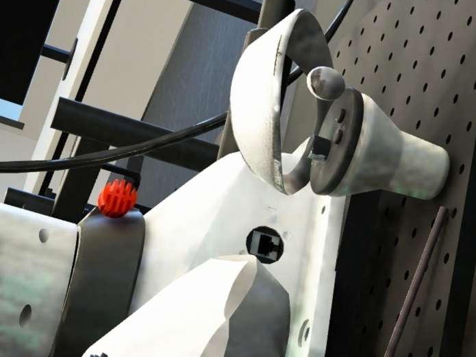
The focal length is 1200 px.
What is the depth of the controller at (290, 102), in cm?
64.4
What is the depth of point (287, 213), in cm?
71.8
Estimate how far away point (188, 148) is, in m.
1.025
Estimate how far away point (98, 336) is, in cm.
66.5
